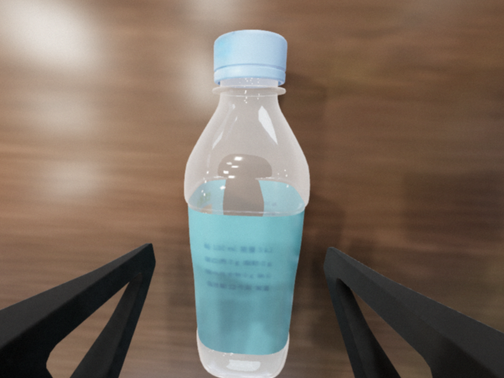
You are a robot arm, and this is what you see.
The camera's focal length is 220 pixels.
how far do I still have to push forward to be even with the surface at (283, 42)

Approx. 1 centimeter.

to get to the surface at (286, 57), which way does the gripper go and how far on each axis

To get to the surface at (286, 57): 2 centimeters right, 9 centimeters up and 1 centimeter forward.

Say how far the tool tip is from the surface at (234, 55).

roughly 9 centimeters

The surface at (283, 42) is to the right of the end effector, true? Answer yes or no.

Yes

